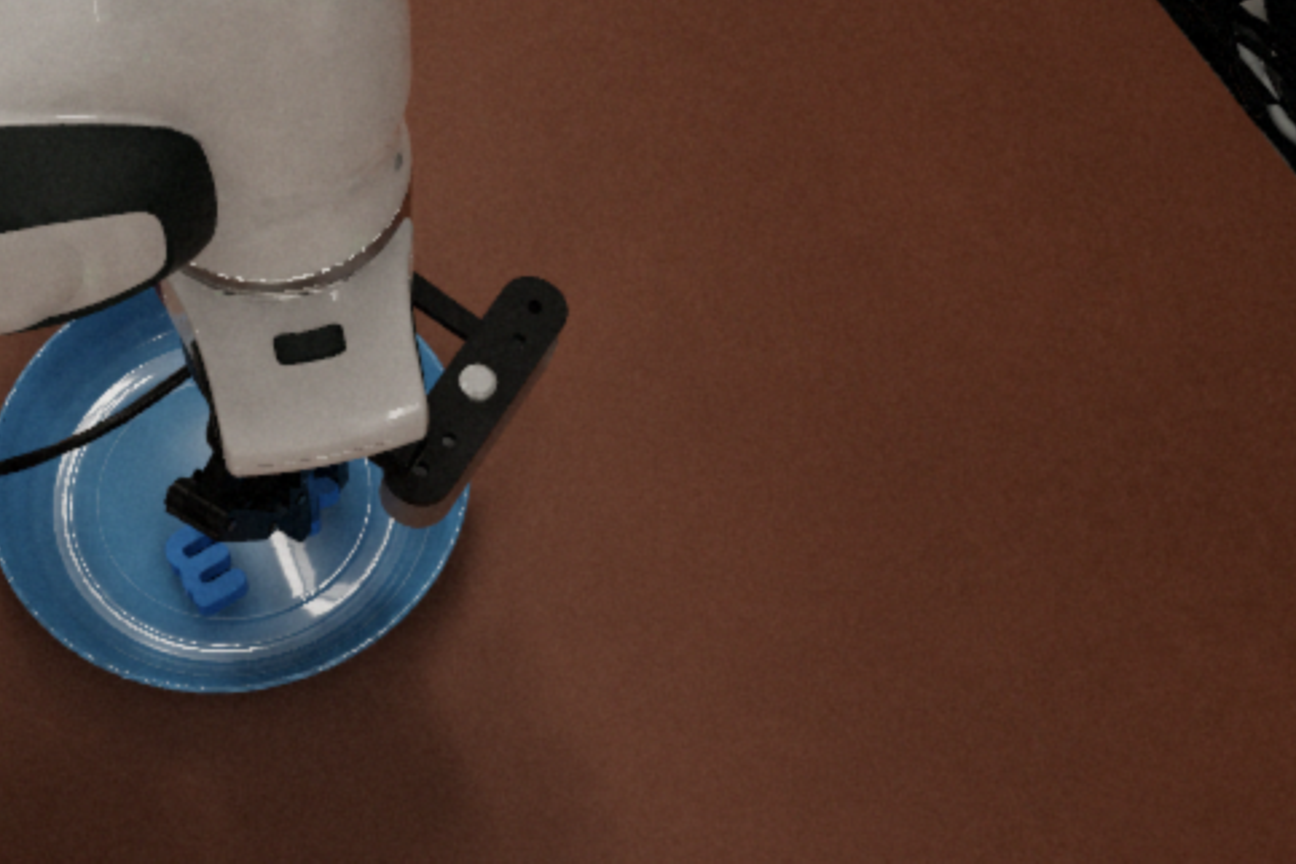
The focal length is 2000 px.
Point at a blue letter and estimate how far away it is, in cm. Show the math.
Location: (221, 556)
Opposite edges: (180, 530), (230, 606)
Size in pixels = √((230 - 180)² + (606 - 530)²) = 91 px
True size ≈ 3.8 cm
Distance from the camera = focal length × true size / size in pixels = 2000 × 3.8 / 91 = 83.5 cm
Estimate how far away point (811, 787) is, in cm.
78.6
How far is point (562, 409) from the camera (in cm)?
87.6
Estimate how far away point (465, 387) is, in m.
0.653
